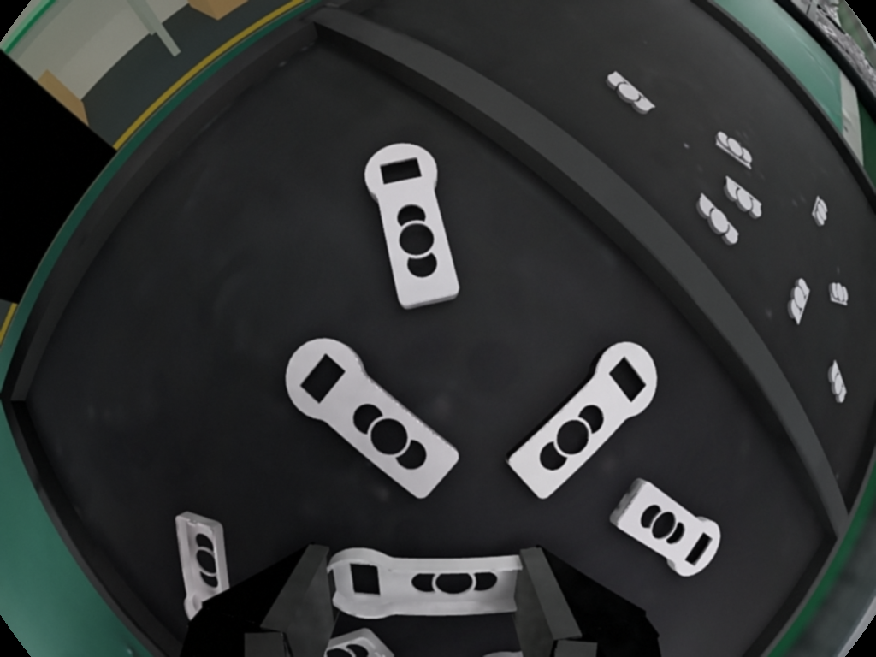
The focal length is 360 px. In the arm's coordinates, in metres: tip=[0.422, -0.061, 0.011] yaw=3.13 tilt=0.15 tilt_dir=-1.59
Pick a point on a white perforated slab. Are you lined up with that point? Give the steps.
White perforated slab: pixel (417, 287)
Where the gripper would land: (425, 564)
Offset right in the image ≈ -0.002 m
Offset up in the image ≈ 0.089 m
Image right, in the arm's axes = (cos(yaw), sin(yaw)) = (cos(3.13), sin(3.13)) = (-1.000, 0.012)
Image up, in the arm's axes = (-sin(yaw), cos(yaw)) = (-0.012, -1.000)
Move = offset right * image right + offset up * image up = -0.002 * (-1.000, 0.012) + 0.089 * (-0.012, -1.000) = (0.001, -0.089) m
New position = tip + move = (0.422, -0.061) + (0.001, -0.089) = (0.423, -0.150) m
Length of the move = sqrt(0.001^2 + (-0.089)^2) = 0.089 m
Lined up (within 0.02 m)? 0.089 >= 0.02, so no
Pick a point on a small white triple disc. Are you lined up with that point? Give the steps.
Small white triple disc: pixel (800, 284)
Where the gripper would land: (425, 564)
Offset right in the image ≈ 0.186 m
Offset up in the image ≈ 0.100 m
Image right, in the arm's axes = (cos(yaw), sin(yaw)) = (cos(3.13), sin(3.13)) = (-1.000, 0.012)
Image up, in the arm's axes = (-sin(yaw), cos(yaw)) = (-0.012, -1.000)
Move = offset right * image right + offset up * image up = 0.186 * (-1.000, 0.012) + 0.100 * (-0.012, -1.000) = (-0.187, -0.098) m
New position = tip + move = (0.422, -0.061) + (-0.187, -0.098) = (0.235, -0.159) m
Length of the move = sqrt((-0.187)^2 + (-0.098)^2) = 0.211 m
Lined up (within 0.02 m)? 0.211 >= 0.02, so no
